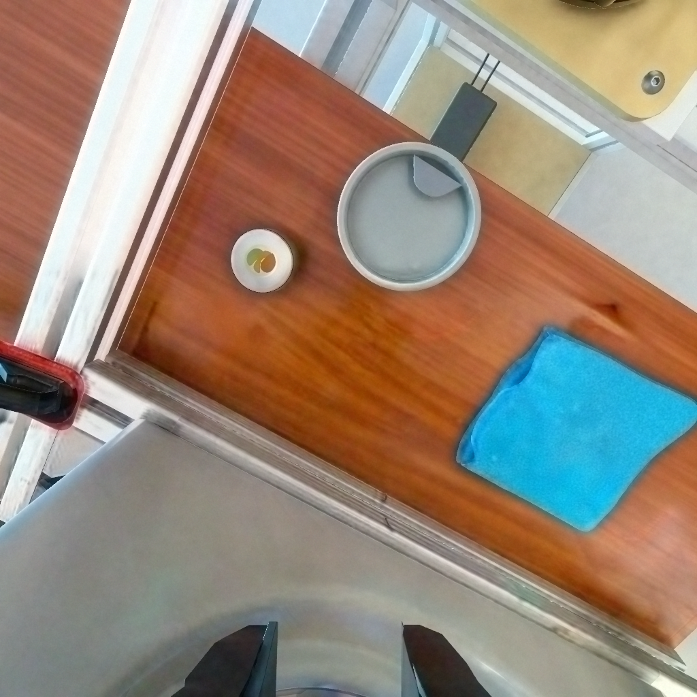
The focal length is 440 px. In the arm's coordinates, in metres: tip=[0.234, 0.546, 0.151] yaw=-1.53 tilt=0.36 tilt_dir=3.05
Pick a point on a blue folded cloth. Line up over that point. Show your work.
Blue folded cloth: pixel (572, 399)
Spot straight below the gripper: (356, 424)
Error right in the picture ~ 0.133 m
Error up in the picture ~ 0.024 m
Picture right, in the arm's axes = (cos(yaw), sin(yaw)) = (cos(-1.53), sin(-1.53)) = (0.041, -0.999)
Picture up, in the arm's axes = (-sin(yaw), cos(yaw)) = (0.999, 0.041)
Move = error right * picture right + error up * picture up = 0.133 * (0.041, -0.999) + 0.024 * (0.999, 0.041) = (0.029, -0.132) m
Target = tip + move = (0.234, 0.546) + (0.029, -0.132) = (0.263, 0.414) m
Distance to move = sqrt(0.029**2 + (-0.132)**2) = 0.135 m
Already lined up (within 0.02 m)? 0.135 >= 0.02, so no
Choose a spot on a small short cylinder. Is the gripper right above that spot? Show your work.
Small short cylinder: pixel (276, 265)
Spot straight below the gripper: (356, 424)
Error right in the picture ~ -0.043 m
Error up in the picture ~ 0.107 m
Picture right, in the arm's axes = (cos(yaw), sin(yaw)) = (cos(-1.53), sin(-1.53)) = (0.041, -0.999)
Picture up, in the arm's axes = (-sin(yaw), cos(yaw)) = (0.999, 0.041)
Move = error right * picture right + error up * picture up = -0.043 * (0.041, -0.999) + 0.107 * (0.999, 0.041) = (0.105, 0.047) m
Target = tip + move = (0.234, 0.546) + (0.105, 0.047) = (0.339, 0.593) m
Distance to move = sqrt(0.105**2 + 0.047**2) = 0.115 m
Lined up (within 0.02 m)? 0.115 >= 0.02, so no
